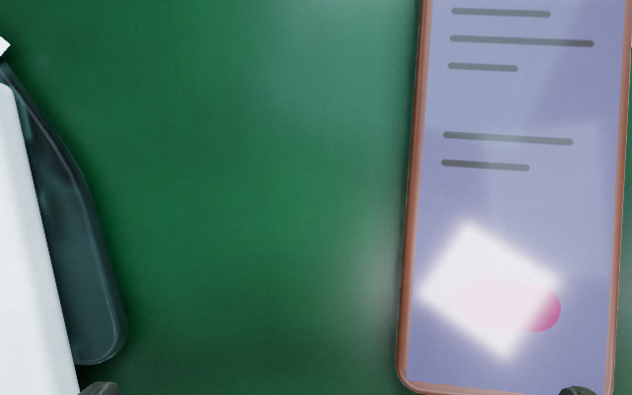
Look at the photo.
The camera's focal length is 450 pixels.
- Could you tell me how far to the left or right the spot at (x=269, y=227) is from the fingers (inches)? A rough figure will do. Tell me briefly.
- Around 1in left.
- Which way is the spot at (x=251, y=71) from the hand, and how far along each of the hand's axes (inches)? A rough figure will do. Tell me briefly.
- 1in left, 2in up and 5in forward in the hand's frame.
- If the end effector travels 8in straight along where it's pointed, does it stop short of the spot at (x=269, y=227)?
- Nope.
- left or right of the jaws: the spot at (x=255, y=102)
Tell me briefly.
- Left, that's it.
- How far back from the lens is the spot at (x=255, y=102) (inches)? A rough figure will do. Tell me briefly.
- I'd say 7in.
